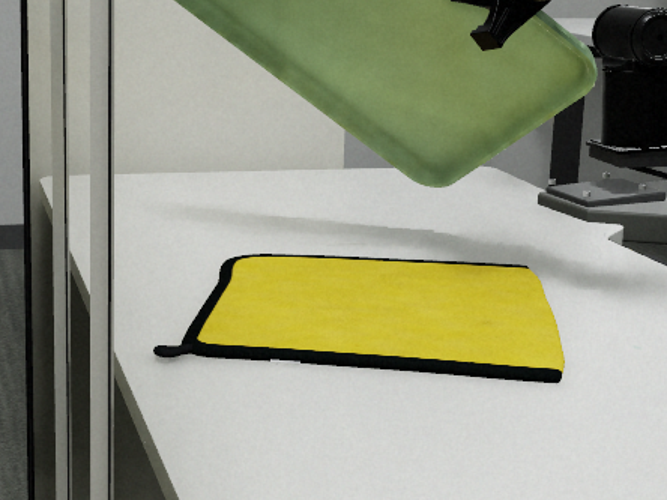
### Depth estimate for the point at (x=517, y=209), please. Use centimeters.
158 centimeters.

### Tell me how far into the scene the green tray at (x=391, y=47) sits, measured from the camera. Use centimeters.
130 centimeters.

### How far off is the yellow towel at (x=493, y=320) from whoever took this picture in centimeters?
112 centimeters.

